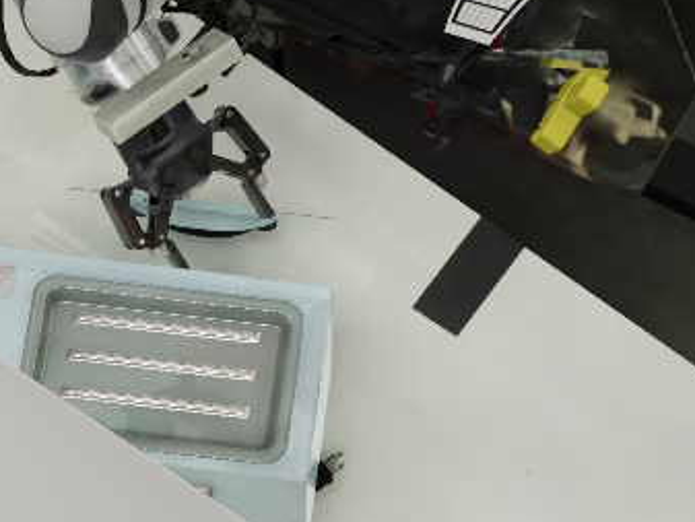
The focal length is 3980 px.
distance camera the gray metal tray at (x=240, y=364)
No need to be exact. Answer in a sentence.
The gray metal tray at (x=240, y=364) sits about 3.3 metres away.
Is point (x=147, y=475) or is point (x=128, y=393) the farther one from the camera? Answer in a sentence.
Point (x=128, y=393) is farther.
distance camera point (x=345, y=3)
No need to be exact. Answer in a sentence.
I'd say 3.8 metres.
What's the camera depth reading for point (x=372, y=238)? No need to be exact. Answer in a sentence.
I'd say 3.6 metres.
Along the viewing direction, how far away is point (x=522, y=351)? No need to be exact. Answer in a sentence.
Its depth is about 3.6 metres.
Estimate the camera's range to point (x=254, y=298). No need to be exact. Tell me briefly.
Depth: 3.4 metres.
